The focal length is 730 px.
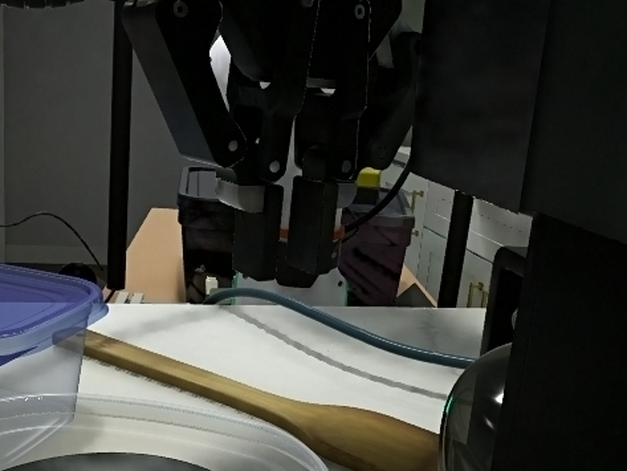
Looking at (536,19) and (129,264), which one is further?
(129,264)

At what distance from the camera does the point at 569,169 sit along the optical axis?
0.381ft

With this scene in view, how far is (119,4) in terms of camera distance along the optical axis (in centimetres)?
114.9

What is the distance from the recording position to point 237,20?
0.25 meters

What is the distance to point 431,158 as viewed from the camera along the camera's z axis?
168 millimetres

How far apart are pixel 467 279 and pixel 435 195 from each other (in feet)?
1.08

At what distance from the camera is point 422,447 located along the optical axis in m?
0.39

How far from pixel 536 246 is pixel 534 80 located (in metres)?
0.03

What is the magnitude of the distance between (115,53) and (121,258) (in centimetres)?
33.8

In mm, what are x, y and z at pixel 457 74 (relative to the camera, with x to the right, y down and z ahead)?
(31, -34, 156)

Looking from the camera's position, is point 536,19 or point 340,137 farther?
point 340,137

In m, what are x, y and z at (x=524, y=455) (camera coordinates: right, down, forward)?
(0.036, 0.037, 0.123)

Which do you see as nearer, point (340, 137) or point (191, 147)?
point (191, 147)

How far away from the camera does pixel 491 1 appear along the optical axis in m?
0.14

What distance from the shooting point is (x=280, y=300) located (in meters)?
0.55

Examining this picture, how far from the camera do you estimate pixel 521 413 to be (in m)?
0.12

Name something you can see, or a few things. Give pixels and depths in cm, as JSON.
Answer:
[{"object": "blue lid", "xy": [37, 313], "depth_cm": 36.0}, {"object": "wooden spatula", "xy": [387, 447], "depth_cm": 38.6}]
